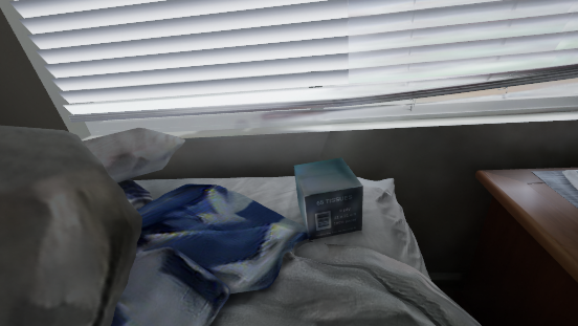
(1) Depth of the spot at pixel <486, 278> from the viewer, in inches?
Solution: 30
(2) Of the tissue box located at <335, 197> and the spot at pixel <46, 189>, which is a longer way from the camera?
Solution: tissue box located at <335, 197>
(3) Can you measure the tissue box located at <335, 197> to the spot at pixel <486, 278>, in inches?
Solution: 26
(4) What is the depth value of the spot at pixel <20, 142>, in inches?
Solution: 11
(5) Going by depth from the camera, is the spot at pixel <406, 258> the nearer one relative to the spot at pixel <152, 272>? (Y/N)
Solution: N.
(6) The spot at pixel <101, 295> and the spot at pixel <358, 198>: which of them is farther from the lens?
Solution: spot at pixel <358, 198>
